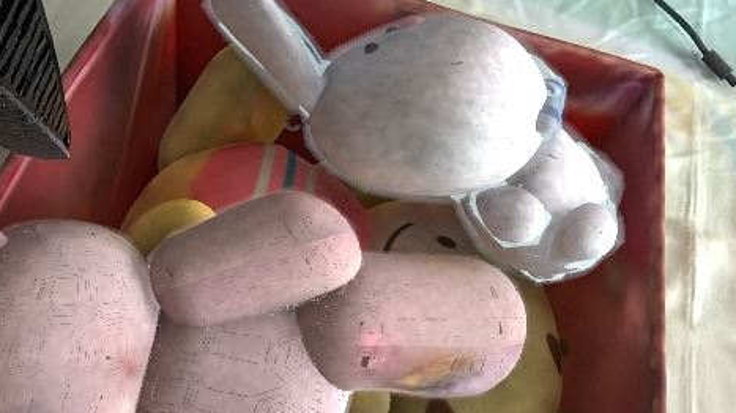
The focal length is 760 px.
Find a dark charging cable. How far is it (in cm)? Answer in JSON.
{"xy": [722, 68], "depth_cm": 46.5}
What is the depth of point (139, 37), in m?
0.274
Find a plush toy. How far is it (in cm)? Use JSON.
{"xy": [456, 139], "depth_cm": 21.1}
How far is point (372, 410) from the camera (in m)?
0.223
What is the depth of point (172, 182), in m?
0.254
